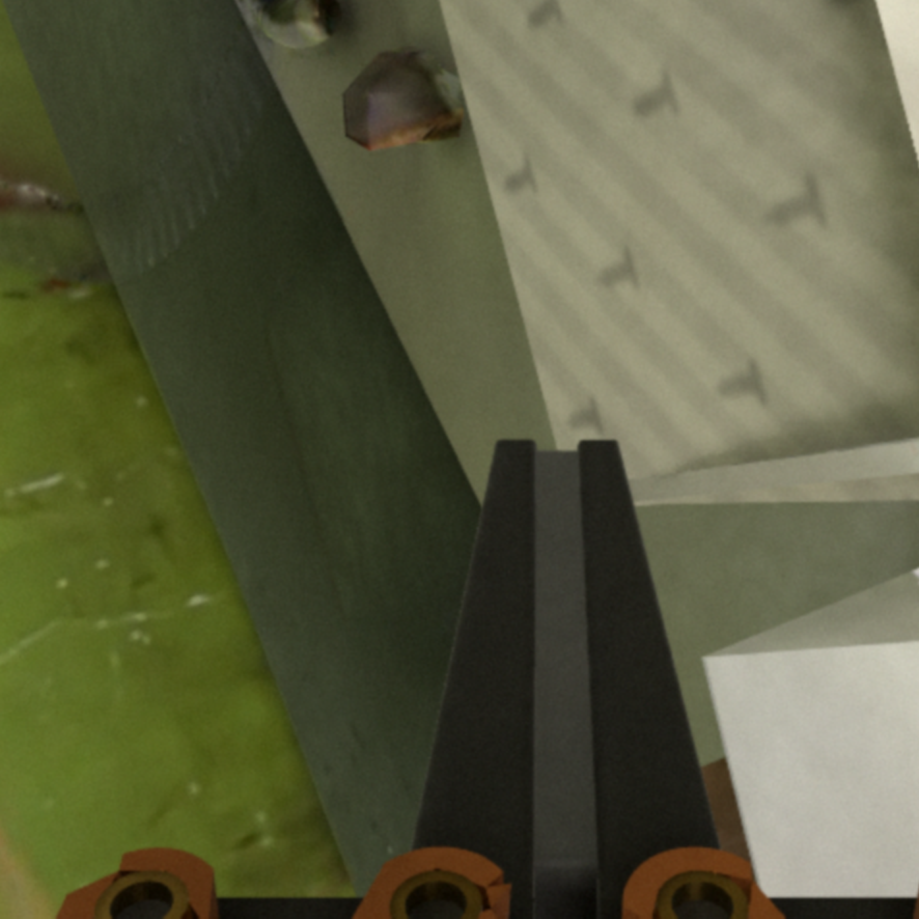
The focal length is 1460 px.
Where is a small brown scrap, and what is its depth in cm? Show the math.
Position in the image: (375, 105)
Opposite edges: (343, 104), (457, 89)
Apparent size = √((457 − 343)² + (104 − 89)²) = 115 px
True size ≈ 3.9 cm
Depth = focal length × true size ÷ apparent size = 1460 × 3.9 ÷ 115 = 49.5 cm
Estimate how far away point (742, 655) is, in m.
0.236
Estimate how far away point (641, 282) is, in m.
0.231
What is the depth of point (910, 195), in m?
0.172
